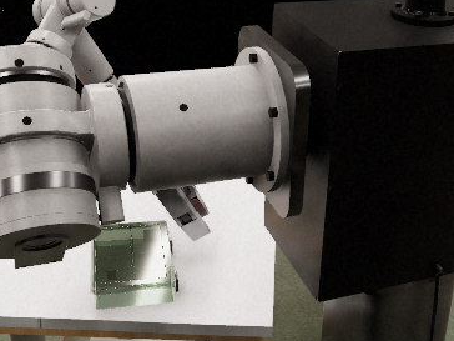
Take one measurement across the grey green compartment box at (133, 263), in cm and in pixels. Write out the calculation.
Actual size: about 13.4 cm
Endpoints: (91, 268), (171, 260)
Size in the image = sqrt((171 - 91)^2 + (268 - 260)^2) = 80 px
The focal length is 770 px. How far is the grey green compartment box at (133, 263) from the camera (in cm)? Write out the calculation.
Distance = focal length * actual size / size in the image = 770 * 13.4 / 80 = 129.0 cm
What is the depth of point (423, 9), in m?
0.799
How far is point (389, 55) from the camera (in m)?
0.725
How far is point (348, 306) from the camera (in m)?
0.941
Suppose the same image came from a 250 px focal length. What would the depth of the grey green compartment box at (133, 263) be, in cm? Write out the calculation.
Distance = focal length * actual size / size in the image = 250 * 13.4 / 80 = 41.9 cm
